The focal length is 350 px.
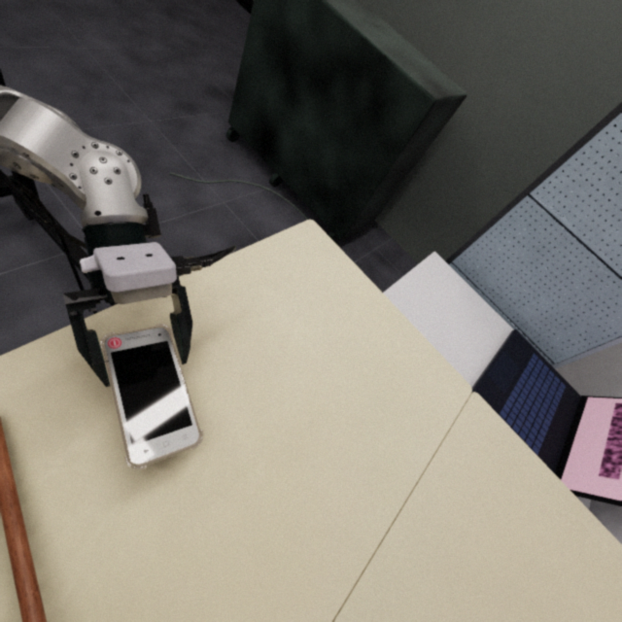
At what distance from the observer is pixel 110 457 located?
328 mm

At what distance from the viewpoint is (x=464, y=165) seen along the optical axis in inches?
63.58

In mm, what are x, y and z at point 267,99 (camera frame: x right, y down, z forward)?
(-202, -988, 1616)

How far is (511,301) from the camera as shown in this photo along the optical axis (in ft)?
3.146

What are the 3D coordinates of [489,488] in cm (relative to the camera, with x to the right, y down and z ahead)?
(24.5, 24.3, 47.4)

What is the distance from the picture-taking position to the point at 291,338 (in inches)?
18.66

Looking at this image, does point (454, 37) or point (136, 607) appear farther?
point (454, 37)

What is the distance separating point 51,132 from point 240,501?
0.364 meters

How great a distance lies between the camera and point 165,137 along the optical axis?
1.734m

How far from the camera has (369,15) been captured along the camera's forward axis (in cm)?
137.8

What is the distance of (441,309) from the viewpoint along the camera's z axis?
0.871 metres

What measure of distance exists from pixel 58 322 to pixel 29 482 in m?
0.992

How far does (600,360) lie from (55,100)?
8.068ft

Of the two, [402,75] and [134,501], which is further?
[402,75]

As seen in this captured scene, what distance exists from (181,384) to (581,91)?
1676 mm

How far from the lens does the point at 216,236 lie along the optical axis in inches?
60.39

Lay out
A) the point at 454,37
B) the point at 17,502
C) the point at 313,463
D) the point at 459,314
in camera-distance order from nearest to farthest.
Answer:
the point at 17,502 < the point at 313,463 < the point at 459,314 < the point at 454,37
